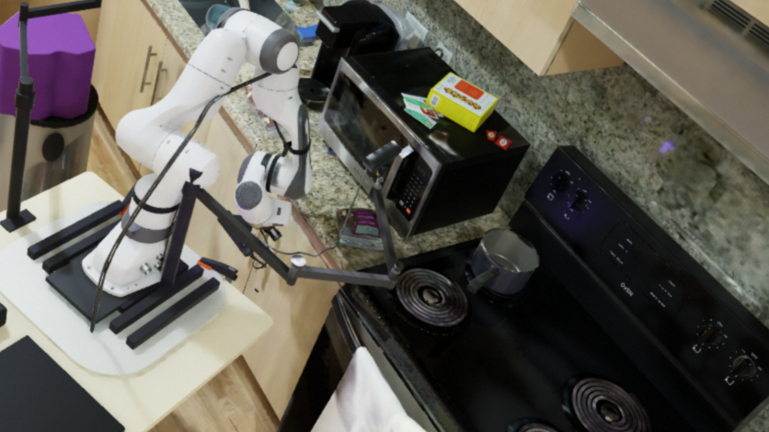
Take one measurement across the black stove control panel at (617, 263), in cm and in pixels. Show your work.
True span ~ 74.0 cm
Endpoints: (535, 178), (761, 410)
Span in pixels = sqrt((761 - 535)**2 + (410 - 178)**2) = 324 px
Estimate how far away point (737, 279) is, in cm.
194.5
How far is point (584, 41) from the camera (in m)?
1.956
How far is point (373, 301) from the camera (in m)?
2.000
